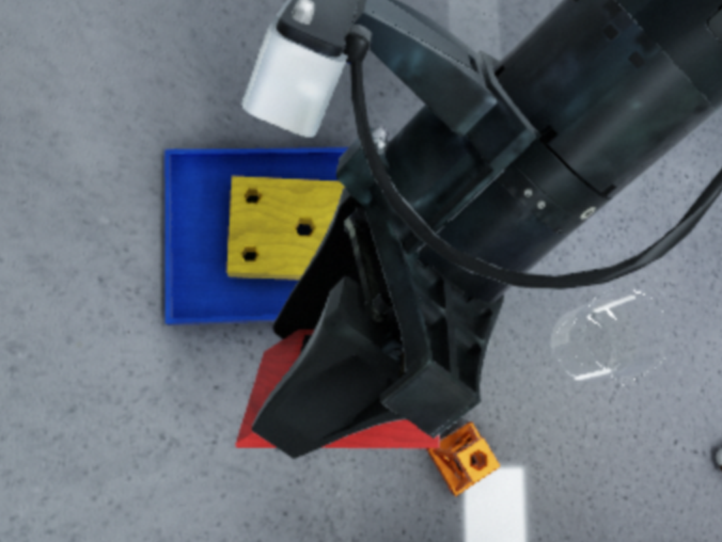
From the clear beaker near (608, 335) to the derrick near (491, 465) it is 0.104 m.
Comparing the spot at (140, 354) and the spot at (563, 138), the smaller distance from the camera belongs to the spot at (563, 138).
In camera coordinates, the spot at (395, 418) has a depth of 0.248 m.
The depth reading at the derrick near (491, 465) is 0.393 m.
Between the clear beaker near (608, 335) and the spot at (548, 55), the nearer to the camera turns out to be the spot at (548, 55).
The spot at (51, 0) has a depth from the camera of 0.469 m.
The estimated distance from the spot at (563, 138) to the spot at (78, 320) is 0.309 m.
